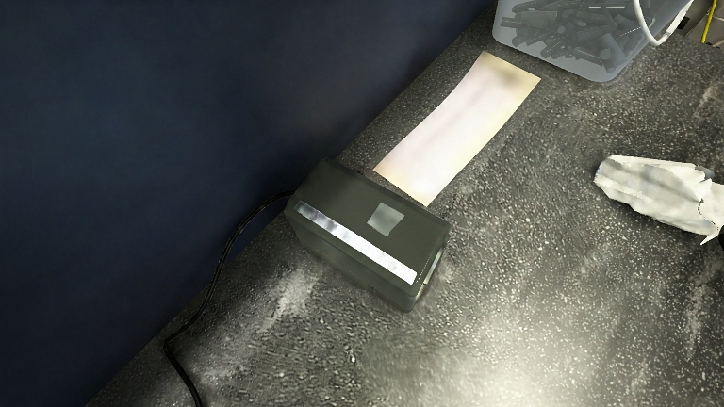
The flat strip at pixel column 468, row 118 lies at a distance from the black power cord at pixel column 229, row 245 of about 35.2 cm.
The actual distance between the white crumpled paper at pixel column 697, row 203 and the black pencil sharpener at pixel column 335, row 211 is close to 36.7 cm.
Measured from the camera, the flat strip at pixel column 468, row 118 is 48.5 cm away.
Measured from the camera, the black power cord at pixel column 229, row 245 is 37.7 cm away.
